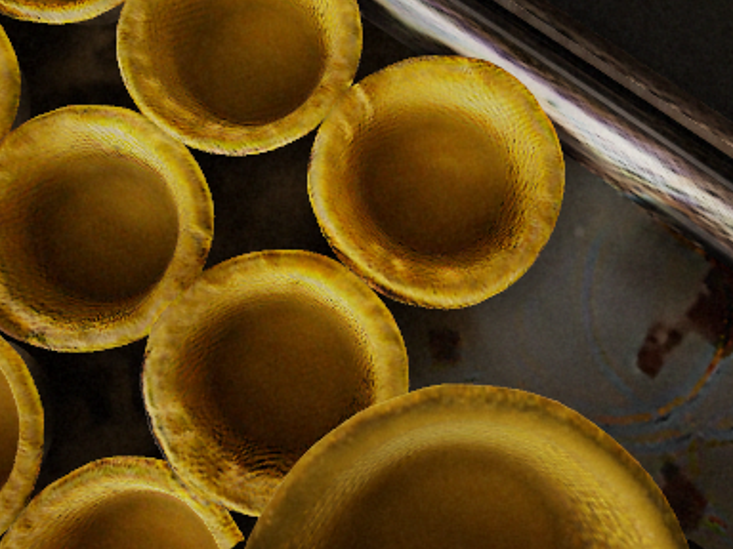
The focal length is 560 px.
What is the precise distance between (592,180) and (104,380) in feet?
0.482

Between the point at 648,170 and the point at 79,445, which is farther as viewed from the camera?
the point at 79,445

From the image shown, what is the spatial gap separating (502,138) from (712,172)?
0.170 ft

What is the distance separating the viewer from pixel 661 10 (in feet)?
0.521

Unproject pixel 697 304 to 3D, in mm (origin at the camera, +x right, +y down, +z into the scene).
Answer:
(90, 8, 146)

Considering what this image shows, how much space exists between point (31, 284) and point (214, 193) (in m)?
0.052

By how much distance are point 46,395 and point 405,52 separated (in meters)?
0.136

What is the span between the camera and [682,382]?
14.6 centimetres

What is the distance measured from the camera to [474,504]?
95 millimetres

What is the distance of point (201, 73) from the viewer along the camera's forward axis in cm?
16.2

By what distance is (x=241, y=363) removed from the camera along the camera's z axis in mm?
158

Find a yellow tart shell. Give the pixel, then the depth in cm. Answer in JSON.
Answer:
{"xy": [411, 170], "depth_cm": 15.3}

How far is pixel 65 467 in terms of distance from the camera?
0.167 metres

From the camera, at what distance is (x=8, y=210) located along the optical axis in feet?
0.515

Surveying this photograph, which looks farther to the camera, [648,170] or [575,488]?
[648,170]

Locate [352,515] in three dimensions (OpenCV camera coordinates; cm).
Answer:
(-0.2, 3.8, 9.4)

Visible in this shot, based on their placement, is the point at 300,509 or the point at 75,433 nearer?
the point at 300,509

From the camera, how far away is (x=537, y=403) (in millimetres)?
80
